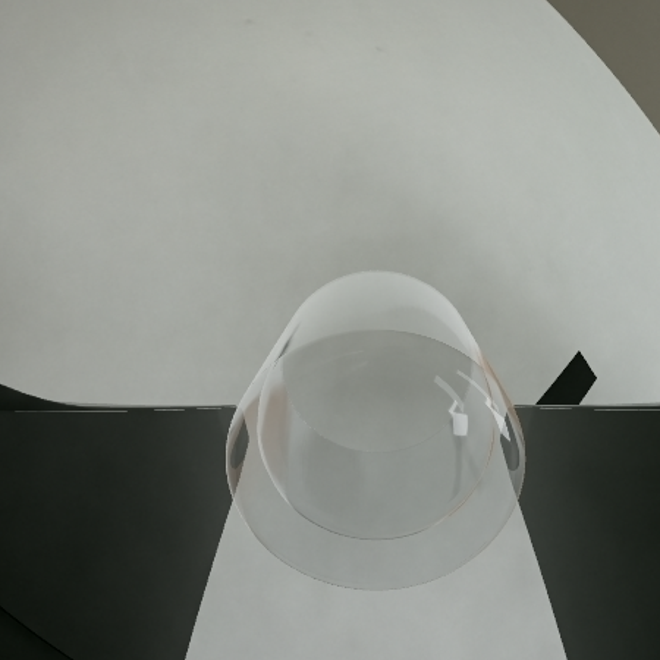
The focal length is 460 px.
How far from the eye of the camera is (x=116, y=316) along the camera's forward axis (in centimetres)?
20.5

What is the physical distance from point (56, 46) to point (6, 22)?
59 millimetres

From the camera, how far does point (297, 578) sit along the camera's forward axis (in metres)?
0.195

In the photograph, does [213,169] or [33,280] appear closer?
[33,280]

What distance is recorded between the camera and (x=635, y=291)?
371mm

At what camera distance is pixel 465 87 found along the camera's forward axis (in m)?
0.370

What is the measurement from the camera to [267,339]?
0.751 ft

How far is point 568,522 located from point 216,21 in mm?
370

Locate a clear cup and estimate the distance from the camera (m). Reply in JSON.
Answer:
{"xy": [330, 440], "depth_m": 0.084}

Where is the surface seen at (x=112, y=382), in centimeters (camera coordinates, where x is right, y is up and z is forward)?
(-10.0, -2.4, 19.5)

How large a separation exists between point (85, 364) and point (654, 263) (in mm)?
518

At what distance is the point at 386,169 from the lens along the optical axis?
0.296 m

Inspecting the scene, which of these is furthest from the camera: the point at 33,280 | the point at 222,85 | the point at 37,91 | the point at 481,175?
the point at 481,175

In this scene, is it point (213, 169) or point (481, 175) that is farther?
point (481, 175)

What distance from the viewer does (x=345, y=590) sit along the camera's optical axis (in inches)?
7.89

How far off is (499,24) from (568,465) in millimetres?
589

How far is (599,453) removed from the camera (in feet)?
0.191

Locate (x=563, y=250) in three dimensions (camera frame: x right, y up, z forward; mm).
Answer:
(193, 66, 343)
